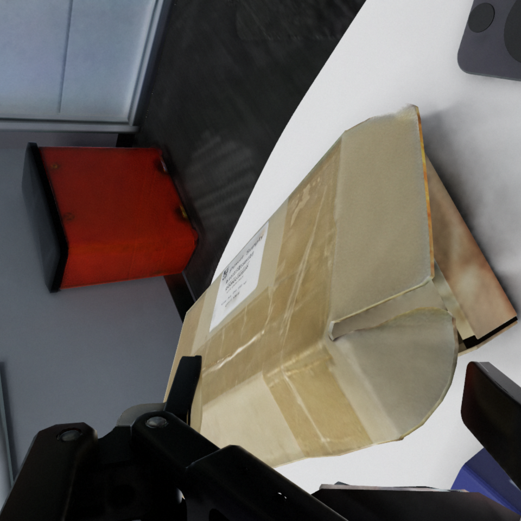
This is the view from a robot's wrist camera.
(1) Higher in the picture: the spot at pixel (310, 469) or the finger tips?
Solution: the finger tips
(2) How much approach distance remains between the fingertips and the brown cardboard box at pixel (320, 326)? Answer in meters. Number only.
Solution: 0.020
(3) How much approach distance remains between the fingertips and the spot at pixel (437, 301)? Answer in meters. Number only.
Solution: 0.093
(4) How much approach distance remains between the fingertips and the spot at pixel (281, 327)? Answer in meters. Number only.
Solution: 0.053
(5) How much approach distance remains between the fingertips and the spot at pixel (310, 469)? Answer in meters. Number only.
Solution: 0.177
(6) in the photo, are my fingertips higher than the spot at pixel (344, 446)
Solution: yes
